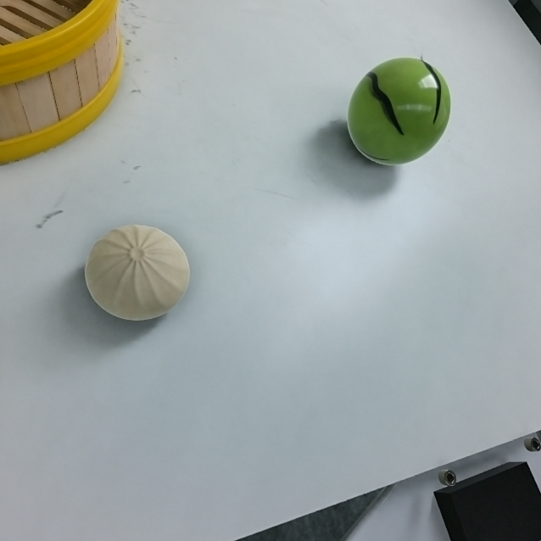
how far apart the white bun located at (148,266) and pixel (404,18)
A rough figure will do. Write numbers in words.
Forty-four centimetres.
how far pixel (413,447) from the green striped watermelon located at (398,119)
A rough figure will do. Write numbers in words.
Twenty-one centimetres.
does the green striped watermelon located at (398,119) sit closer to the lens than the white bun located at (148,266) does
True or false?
False.
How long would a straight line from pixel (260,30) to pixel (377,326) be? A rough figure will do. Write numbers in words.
Twenty-nine centimetres.
